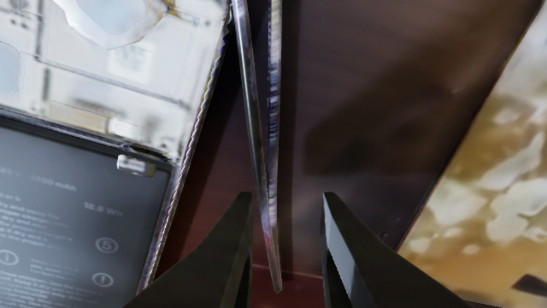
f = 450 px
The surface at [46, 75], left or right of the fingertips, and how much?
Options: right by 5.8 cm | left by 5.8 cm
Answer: left by 5.8 cm
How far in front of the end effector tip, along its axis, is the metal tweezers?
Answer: 0.8 cm.
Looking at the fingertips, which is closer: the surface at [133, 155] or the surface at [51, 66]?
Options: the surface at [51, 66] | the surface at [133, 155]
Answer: the surface at [133, 155]
